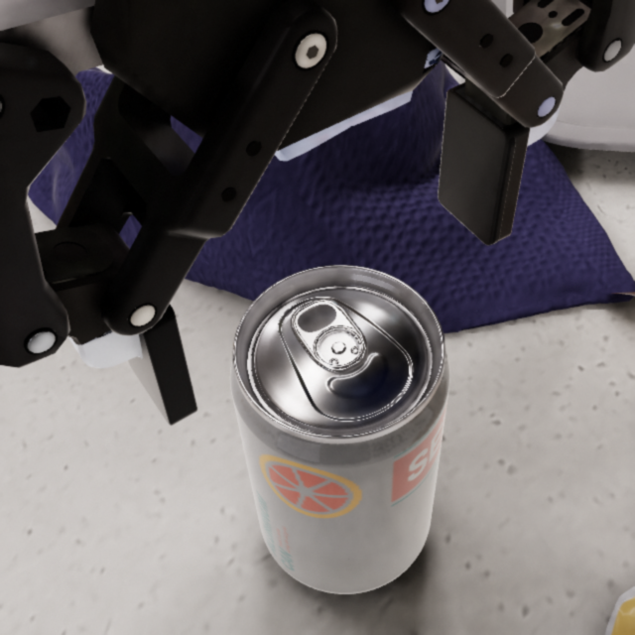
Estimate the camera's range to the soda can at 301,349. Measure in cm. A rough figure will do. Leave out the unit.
24

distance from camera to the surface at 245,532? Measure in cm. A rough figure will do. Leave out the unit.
32

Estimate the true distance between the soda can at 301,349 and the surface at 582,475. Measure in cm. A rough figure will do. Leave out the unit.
14

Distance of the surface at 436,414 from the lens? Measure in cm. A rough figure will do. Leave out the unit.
23

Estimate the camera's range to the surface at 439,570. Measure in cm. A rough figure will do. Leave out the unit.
31

